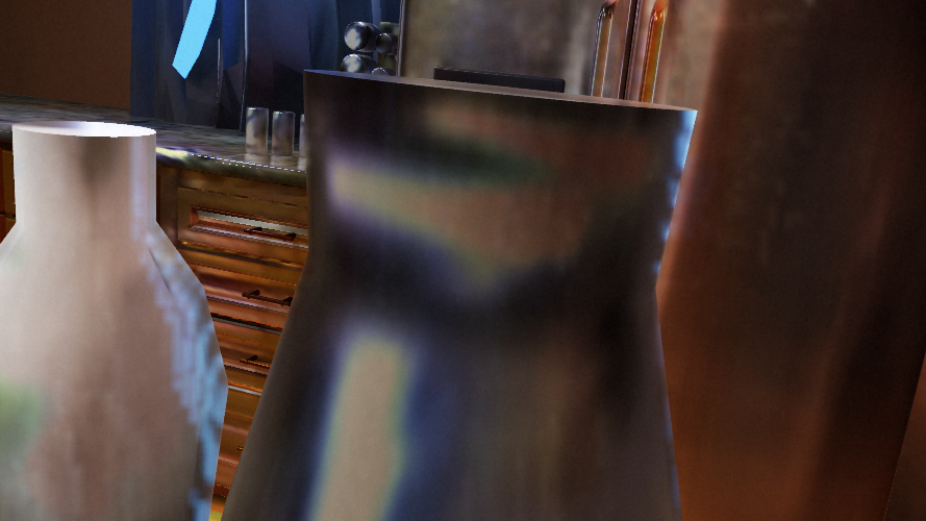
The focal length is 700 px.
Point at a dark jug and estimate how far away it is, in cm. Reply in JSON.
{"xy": [464, 363], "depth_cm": 10.7}
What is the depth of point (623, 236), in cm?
11.1
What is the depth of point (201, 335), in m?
0.159
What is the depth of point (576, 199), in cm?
10.5
